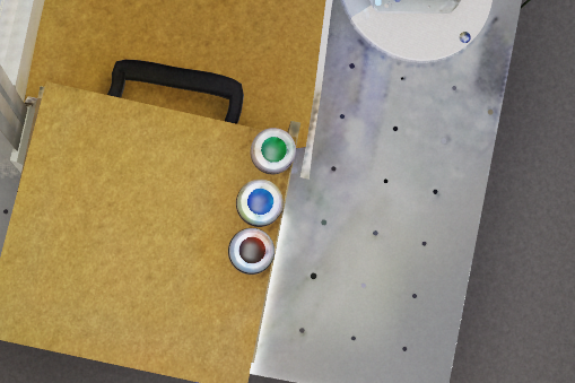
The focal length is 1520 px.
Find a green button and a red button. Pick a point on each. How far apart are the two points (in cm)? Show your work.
Green button: pixel (263, 135), depth ≈ 235.4 cm
Red button: pixel (242, 267), depth ≈ 232.8 cm
Difference across the image ≈ 20.5 cm
Depth difference = 235.4 - 232.8 = 2.6 cm
Distance = √(difference across the image² + depth difference²) = √(20.5² + 2.6²) = 20.7 cm
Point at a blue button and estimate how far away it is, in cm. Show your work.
Pixel: (243, 193)
Edges: (236, 203), (283, 203)
Apparent size = 283 - 236 = 47 px
Physical size ≈ 7.2 cm
Depth = focal length × physical size / apparent size = 1520 × 7.2 / 47 = 232.9 cm
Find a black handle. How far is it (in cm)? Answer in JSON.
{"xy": [172, 76], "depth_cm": 246.6}
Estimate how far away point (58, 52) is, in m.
2.632
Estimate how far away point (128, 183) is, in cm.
237.7
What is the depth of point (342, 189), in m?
2.807
